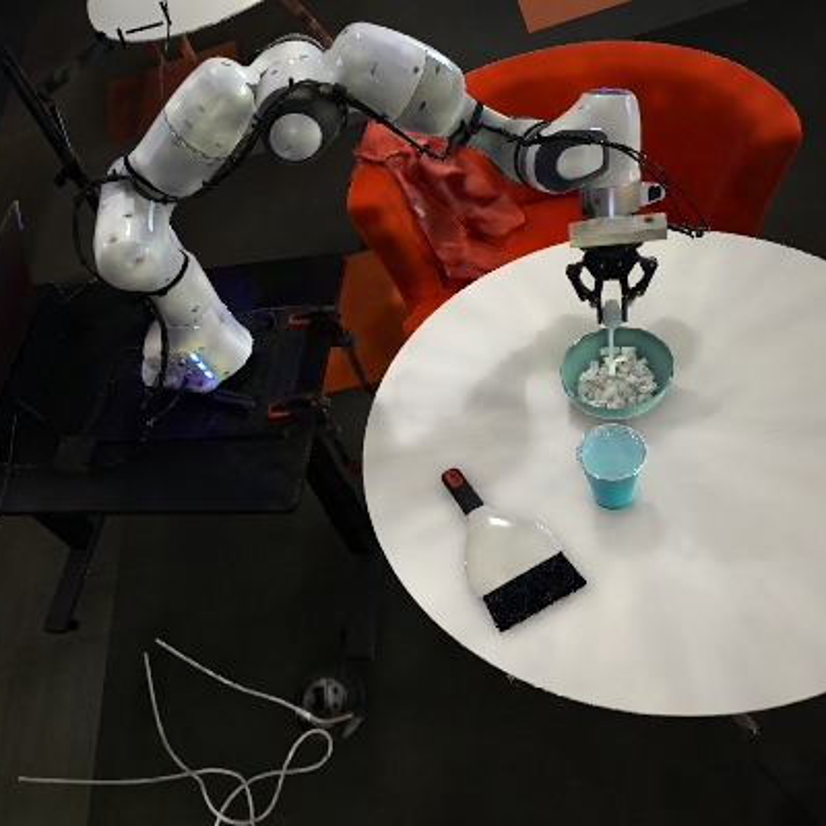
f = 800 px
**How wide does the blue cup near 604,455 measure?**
0.09 m.

